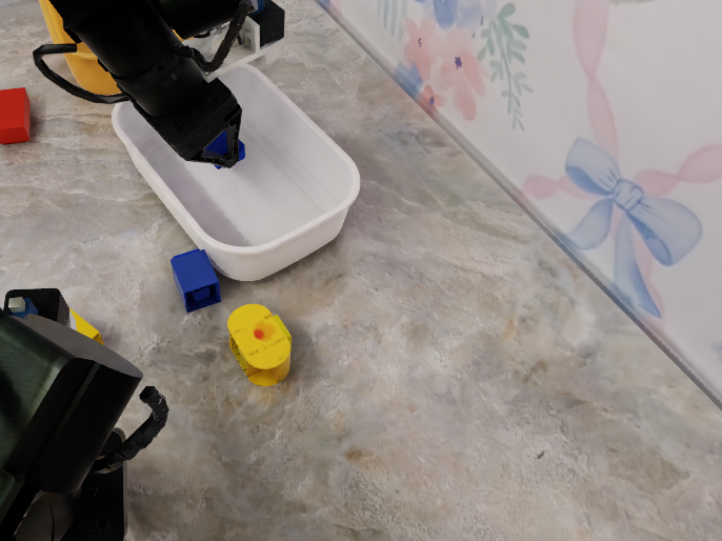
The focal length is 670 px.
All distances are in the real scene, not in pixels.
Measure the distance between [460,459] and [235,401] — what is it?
184 millimetres

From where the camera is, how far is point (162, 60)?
0.49m

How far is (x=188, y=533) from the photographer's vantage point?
477mm

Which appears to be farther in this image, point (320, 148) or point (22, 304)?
point (320, 148)

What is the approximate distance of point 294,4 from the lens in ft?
2.89

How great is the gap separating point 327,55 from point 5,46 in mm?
389

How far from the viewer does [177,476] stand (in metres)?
0.50

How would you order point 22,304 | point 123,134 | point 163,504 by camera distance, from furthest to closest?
point 123,134, point 163,504, point 22,304

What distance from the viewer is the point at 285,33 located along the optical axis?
0.84 meters

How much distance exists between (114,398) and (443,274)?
1.332ft

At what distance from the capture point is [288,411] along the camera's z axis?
1.777ft

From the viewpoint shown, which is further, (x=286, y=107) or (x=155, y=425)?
(x=286, y=107)

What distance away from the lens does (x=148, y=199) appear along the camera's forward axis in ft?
2.16

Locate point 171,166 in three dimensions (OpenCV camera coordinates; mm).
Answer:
(-197, -108, 682)

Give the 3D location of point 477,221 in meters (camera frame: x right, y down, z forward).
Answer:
(0.116, -0.049, 0.685)

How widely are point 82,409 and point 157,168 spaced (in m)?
0.45

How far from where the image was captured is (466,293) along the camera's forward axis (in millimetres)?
631
